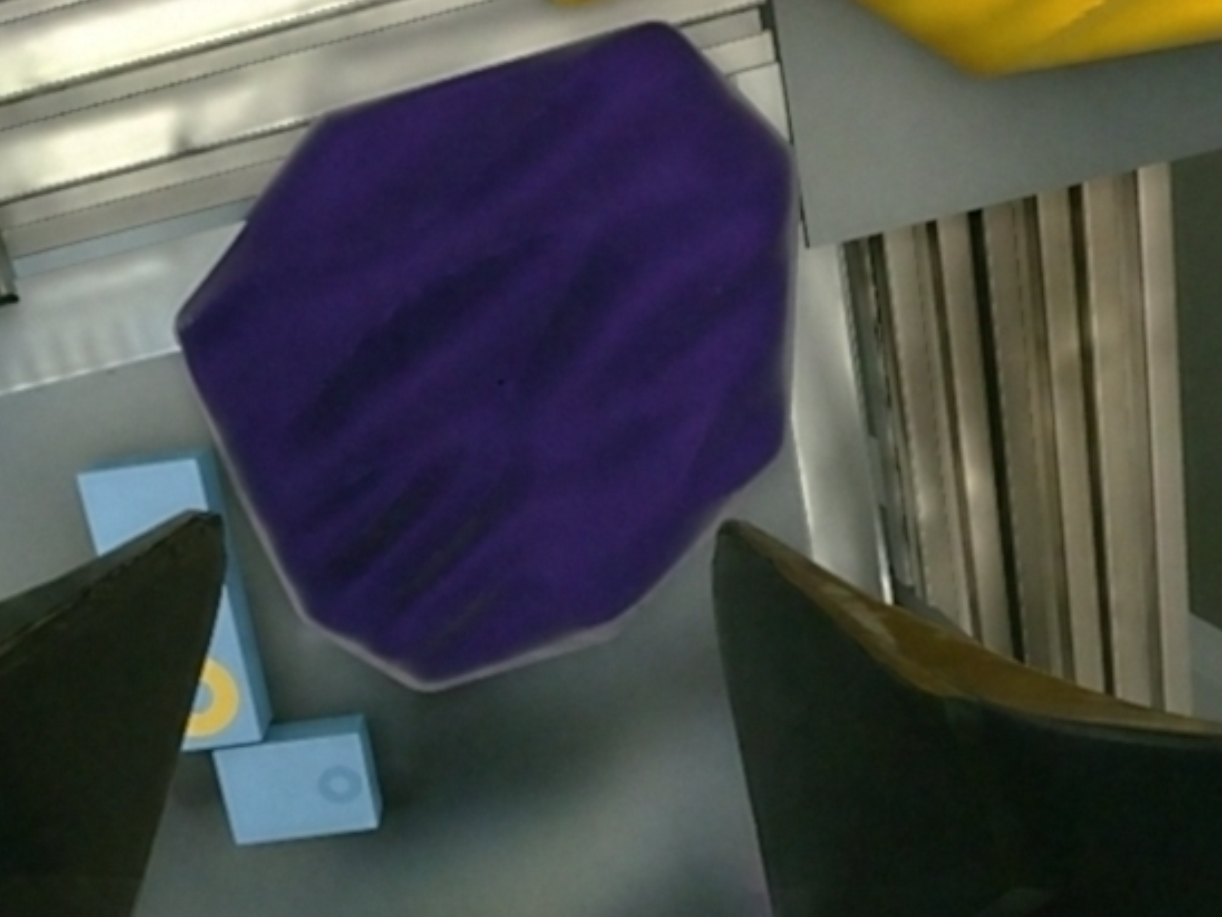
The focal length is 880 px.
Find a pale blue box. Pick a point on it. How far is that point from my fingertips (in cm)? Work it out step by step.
Where the fingertips would meet: pixel (465, 506), depth ≈ 14.5 cm
Pale blue box: pixel (302, 782), depth ≈ 33.4 cm
Forward = object depth - fingertip depth = 33.4 - 14.5 = 18.9 cm
Right of the fingertips ≈ -7.0 cm
Down from the fingertips ≈ 11.6 cm
Straight-line distance = √(forward² + right² + down²) = √(18.9² + (-7.0)² + 11.6²) = 23.3 cm
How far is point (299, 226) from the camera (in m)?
0.288
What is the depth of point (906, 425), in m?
0.317
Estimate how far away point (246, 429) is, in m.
0.306
